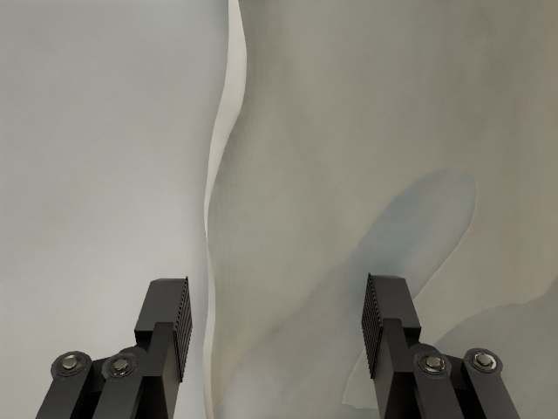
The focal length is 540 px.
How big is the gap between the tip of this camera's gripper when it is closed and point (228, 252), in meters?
0.042

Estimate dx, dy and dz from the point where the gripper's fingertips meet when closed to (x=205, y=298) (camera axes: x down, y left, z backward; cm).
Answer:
(0.8, 2.5, -4.9)

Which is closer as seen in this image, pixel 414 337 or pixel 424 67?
pixel 414 337

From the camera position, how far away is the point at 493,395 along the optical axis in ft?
0.329

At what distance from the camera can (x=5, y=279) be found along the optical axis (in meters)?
0.191

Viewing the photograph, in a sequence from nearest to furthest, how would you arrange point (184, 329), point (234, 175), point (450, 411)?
point (450, 411)
point (184, 329)
point (234, 175)

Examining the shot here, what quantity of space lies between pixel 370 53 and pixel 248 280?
8.2 cm

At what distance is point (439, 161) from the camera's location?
17.6 centimetres

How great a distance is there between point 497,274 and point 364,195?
5.2 cm

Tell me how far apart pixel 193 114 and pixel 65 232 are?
61mm

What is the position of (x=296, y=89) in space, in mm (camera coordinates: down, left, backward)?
(-37, -5, -169)

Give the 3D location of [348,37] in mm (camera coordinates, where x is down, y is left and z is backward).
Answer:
(-54, -22, -169)

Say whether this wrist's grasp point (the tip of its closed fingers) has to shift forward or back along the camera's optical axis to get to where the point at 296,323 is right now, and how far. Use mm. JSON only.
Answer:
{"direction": "forward", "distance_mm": 43}

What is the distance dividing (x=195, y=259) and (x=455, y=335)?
0.299 ft

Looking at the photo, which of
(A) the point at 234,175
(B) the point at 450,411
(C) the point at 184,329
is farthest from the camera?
(A) the point at 234,175

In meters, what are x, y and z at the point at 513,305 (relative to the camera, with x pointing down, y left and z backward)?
(0.032, -0.078, -0.181)

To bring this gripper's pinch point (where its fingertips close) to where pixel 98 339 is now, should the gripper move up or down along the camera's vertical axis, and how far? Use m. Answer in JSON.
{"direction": "down", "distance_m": 0.023}

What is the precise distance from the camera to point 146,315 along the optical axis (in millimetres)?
118

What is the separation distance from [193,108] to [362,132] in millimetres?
58

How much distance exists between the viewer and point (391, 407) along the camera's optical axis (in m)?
0.110

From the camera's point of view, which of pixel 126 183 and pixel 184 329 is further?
pixel 126 183

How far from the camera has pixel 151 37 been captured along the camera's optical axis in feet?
0.611

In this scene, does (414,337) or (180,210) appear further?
(180,210)

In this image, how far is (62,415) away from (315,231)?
0.321 ft

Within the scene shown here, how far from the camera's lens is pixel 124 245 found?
0.621ft

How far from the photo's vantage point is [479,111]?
0.567 ft

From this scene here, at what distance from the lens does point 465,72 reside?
172mm
